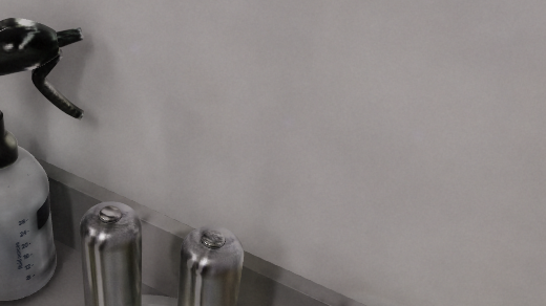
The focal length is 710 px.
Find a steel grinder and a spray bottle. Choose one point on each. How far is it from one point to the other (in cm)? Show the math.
Steel grinder: at (217, 272), depth ≈ 53.5 cm
Spray bottle: at (18, 257), depth ≈ 72.4 cm
Gap across the image ≈ 20.1 cm
Depth gap = 72.4 − 53.5 = 18.9 cm
Total distance = √(gap across the image² + depth gap²) = √(20.1² + 18.9²) = 27.6 cm
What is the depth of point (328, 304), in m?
0.660
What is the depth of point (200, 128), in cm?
64.9
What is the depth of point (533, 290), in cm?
56.2
